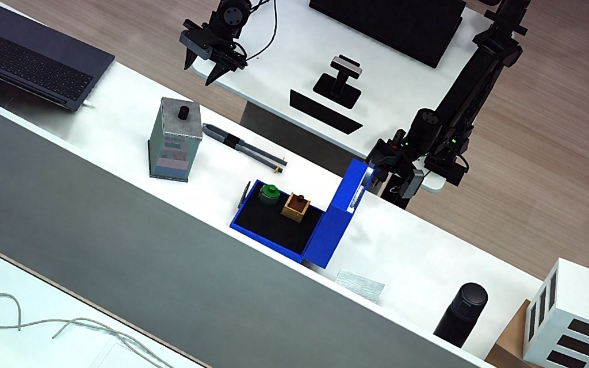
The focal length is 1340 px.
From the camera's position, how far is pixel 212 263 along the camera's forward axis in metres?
2.407

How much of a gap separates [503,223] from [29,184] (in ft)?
7.402

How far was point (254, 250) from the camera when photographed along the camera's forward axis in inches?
92.68

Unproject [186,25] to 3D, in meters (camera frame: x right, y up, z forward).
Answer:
(-0.233, 0.341, 2.865)

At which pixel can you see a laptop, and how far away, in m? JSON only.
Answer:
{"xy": [56, 70], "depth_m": 3.056}

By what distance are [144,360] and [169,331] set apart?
7.3cm

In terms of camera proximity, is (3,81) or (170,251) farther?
(3,81)

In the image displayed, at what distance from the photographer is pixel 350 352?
240.2 centimetres

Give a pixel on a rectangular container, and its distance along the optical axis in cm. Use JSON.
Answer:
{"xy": [177, 155], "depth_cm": 288.2}

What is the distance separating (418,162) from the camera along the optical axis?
3255 millimetres

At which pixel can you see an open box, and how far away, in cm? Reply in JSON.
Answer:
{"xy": [298, 216], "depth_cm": 287.7}

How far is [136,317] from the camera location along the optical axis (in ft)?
8.391

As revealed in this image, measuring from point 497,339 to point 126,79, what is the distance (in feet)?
3.485

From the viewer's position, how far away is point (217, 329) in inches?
98.26

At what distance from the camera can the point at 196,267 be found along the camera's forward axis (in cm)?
242.7

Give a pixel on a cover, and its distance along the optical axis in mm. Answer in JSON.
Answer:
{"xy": [180, 123], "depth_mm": 2865}

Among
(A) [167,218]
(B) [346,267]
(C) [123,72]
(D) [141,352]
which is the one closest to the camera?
(A) [167,218]

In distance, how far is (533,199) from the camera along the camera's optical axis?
14.870 feet

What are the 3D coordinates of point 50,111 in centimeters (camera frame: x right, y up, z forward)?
(-54.2, 16.1, 297.2)

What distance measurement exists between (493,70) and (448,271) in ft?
1.530

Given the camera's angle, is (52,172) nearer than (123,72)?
Yes
